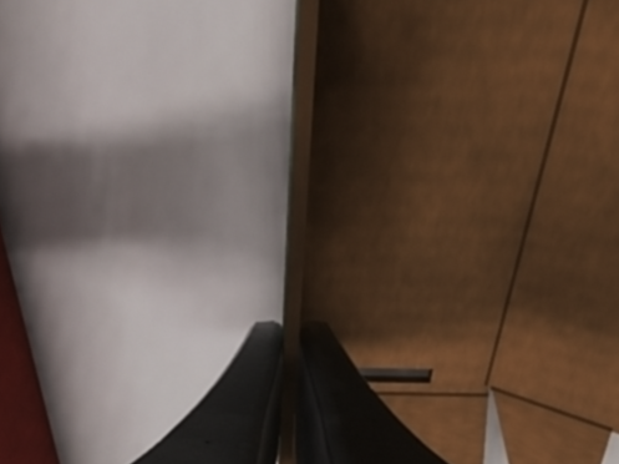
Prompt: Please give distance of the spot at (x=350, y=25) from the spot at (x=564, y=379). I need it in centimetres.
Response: About 9.4 centimetres

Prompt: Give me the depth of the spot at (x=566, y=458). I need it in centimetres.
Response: About 14.3 centimetres

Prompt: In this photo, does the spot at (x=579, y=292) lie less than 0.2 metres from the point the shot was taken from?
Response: Yes

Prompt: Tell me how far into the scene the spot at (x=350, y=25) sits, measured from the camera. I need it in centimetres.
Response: About 10.8 centimetres

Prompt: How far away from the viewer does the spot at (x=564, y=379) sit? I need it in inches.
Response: About 5.5 inches

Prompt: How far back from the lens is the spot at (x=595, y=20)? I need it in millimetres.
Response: About 109 millimetres

